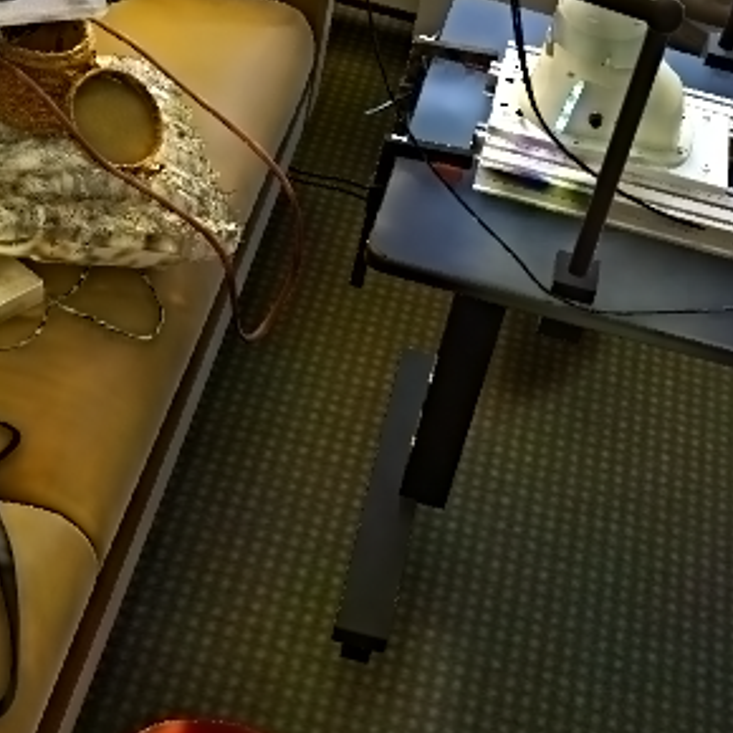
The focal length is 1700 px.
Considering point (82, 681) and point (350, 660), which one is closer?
point (82, 681)

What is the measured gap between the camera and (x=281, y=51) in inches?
106.16

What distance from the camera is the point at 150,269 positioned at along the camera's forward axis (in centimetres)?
222.5

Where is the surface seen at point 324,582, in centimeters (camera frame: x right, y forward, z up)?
(-6.0, 248.8, -31.4)

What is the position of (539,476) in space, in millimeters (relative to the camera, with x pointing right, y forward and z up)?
(278, 2729, -177)

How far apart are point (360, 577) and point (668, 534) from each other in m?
0.577

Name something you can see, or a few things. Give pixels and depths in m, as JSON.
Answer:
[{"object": "charger", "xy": [6, 284], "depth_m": 2.104}, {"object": "round wicker bag", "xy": [44, 82], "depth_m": 2.075}]

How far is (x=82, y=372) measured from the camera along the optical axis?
6.745 feet

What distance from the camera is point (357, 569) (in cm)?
238.6

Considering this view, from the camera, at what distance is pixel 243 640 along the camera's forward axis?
238.6 centimetres

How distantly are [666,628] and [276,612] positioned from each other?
1.925 ft

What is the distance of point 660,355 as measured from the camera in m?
3.009

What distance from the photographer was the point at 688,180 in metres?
2.030

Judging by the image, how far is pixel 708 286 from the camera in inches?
77.30

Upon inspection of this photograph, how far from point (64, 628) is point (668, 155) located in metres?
0.892

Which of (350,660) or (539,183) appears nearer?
(539,183)

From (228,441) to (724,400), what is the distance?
2.909 feet
